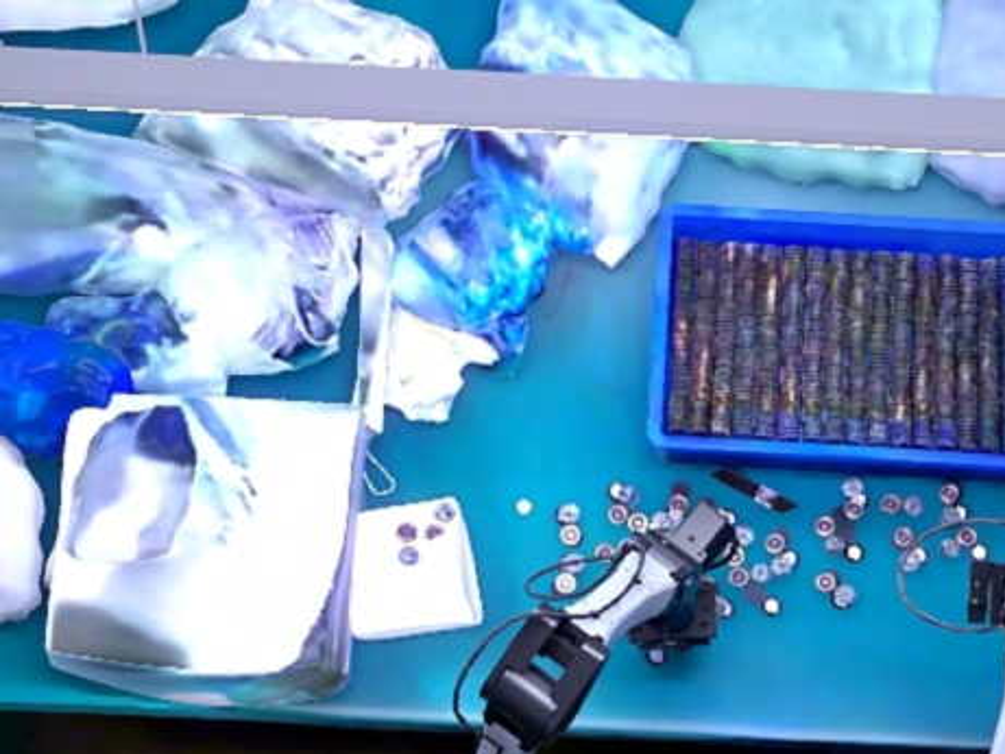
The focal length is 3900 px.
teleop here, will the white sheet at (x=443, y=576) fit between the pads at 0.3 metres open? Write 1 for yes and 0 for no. 1
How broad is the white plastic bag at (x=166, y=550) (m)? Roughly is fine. 0.3 metres
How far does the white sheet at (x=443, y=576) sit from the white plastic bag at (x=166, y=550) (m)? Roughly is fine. 0.3 metres
